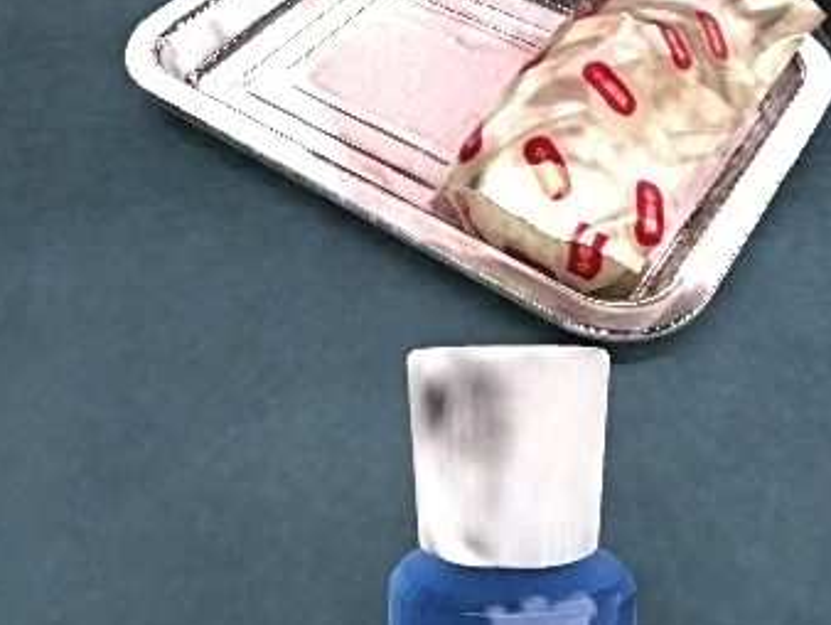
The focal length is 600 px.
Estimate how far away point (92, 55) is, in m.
0.269
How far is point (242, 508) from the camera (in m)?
0.178
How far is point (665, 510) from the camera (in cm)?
17.8
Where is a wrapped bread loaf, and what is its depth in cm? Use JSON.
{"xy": [586, 168], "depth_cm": 17.7}
